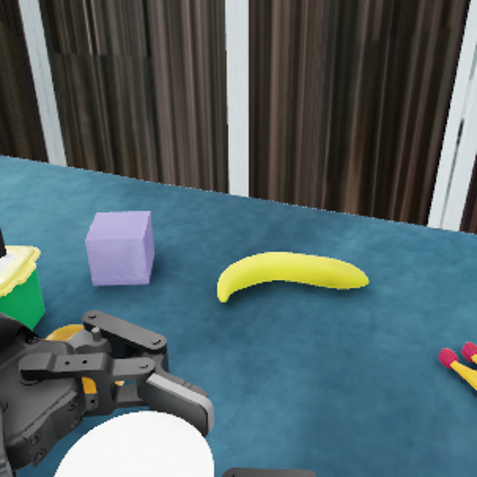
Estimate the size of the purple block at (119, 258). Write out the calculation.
Real size ≈ 9.3 cm
Edge pixels: (118, 212), (120, 284)
Size in pixels = √((120 − 118)² + (284 − 212)²) = 72 px
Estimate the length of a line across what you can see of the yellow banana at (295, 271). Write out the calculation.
Real size ≈ 16.2 cm
Edge pixels: (219, 280), (352, 265)
Size in pixels = √((352 − 219)² + (280 − 265)²) = 134 px
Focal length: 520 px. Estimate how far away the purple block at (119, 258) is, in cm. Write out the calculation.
Distance from the camera = focal length × real size / size in pixels = 520 × 9.3 / 72 = 67.2 cm
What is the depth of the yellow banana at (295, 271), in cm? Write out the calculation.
Distance from the camera = focal length × real size / size in pixels = 520 × 16.2 / 134 = 62.9 cm
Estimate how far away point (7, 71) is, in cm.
129.3
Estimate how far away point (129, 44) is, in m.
1.30
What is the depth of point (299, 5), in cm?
101.1
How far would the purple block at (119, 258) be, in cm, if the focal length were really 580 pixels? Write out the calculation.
Distance from the camera = focal length × real size / size in pixels = 580 × 9.3 / 72 = 74.9 cm
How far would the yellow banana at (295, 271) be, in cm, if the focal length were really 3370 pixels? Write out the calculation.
Distance from the camera = focal length × real size / size in pixels = 3370 × 16.2 / 134 = 407.4 cm
